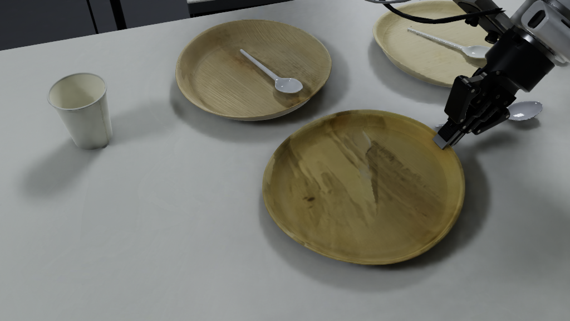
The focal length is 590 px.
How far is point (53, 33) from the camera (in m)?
2.381
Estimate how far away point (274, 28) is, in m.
1.026
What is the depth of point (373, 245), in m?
0.728
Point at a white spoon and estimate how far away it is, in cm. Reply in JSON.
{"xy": [283, 84], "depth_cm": 94.4}
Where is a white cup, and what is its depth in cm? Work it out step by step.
Location: (86, 88)
Edge pixels: (66, 75), (109, 141)
Size in pixels = sqrt((109 - 66)^2 + (141 - 75)^2) = 79 px
Physical size ≈ 10.9 cm
Depth = focal length * physical size / size in pixels = 590 * 10.9 / 79 = 81.4 cm
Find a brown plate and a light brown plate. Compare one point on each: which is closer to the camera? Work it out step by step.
Brown plate: pixel (309, 189), depth ≈ 78.8 cm
Light brown plate: pixel (203, 82), depth ≈ 95.5 cm
Depths: 78.8 < 95.5
Closer to the camera: brown plate
